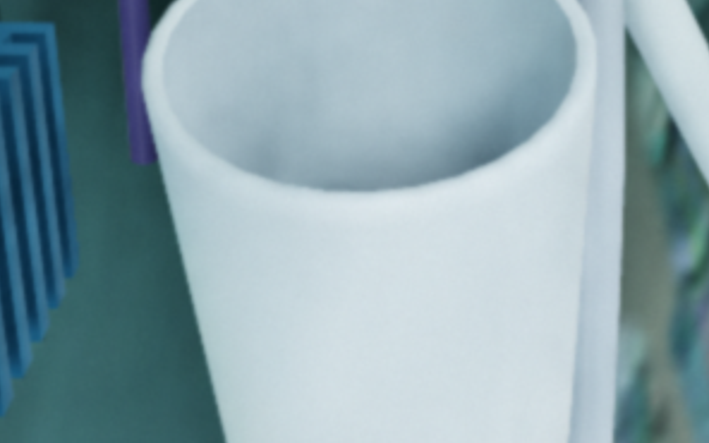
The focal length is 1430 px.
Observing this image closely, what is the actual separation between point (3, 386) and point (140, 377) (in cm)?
4.6

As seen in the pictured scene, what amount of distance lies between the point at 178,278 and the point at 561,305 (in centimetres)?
3.8

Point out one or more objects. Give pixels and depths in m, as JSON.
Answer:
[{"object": "white socket", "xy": [346, 293], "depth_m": 0.084}]

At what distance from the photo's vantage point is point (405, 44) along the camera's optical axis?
10.4 centimetres

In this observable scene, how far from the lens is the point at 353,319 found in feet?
0.281

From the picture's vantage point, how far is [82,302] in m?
0.119

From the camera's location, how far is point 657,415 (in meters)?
0.143

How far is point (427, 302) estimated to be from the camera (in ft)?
0.278

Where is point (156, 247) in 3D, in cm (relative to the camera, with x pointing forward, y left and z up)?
(11.9, 1.6, -0.2)

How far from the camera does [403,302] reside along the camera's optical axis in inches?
3.33

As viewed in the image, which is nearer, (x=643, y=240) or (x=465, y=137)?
(x=465, y=137)

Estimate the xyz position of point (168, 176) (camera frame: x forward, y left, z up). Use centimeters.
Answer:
(8.8, 1.1, 0.3)

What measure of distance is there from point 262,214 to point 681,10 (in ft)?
0.136

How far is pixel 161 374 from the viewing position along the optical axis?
0.405ft

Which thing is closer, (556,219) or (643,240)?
(556,219)

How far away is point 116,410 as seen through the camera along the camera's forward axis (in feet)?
0.405

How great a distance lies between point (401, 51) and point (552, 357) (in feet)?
0.082
